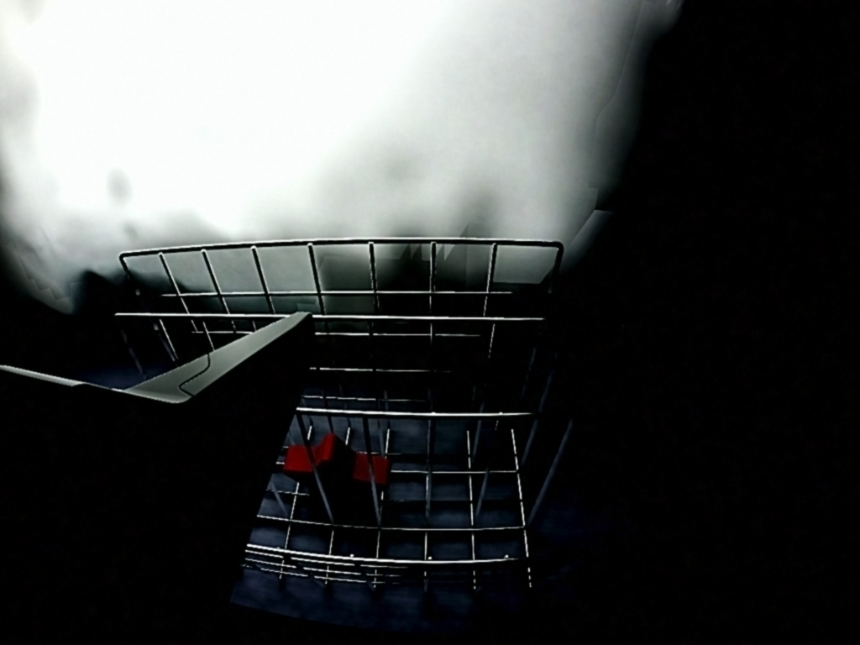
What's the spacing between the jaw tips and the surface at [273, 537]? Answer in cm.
20.7 centimeters.
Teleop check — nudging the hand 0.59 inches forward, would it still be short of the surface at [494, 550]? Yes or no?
Yes.
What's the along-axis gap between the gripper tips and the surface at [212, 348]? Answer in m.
0.063 meters.
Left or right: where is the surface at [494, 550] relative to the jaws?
Right.
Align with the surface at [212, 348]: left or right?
Left.
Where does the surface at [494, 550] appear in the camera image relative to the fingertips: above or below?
Below.
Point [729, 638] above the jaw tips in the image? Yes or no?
No.
